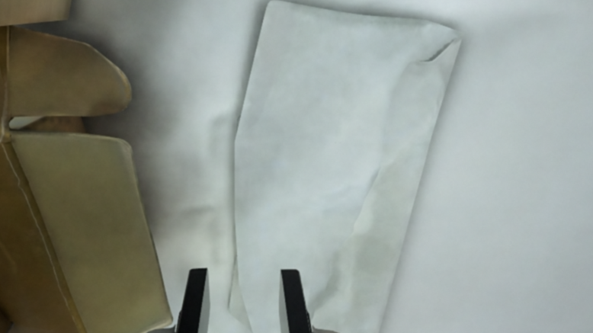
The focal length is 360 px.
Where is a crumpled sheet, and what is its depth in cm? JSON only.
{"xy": [298, 168], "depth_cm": 17.9}
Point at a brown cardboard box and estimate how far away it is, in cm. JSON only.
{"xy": [43, 177], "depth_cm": 13.4}
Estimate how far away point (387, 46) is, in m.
0.154
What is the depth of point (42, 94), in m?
0.132
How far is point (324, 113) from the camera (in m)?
0.166
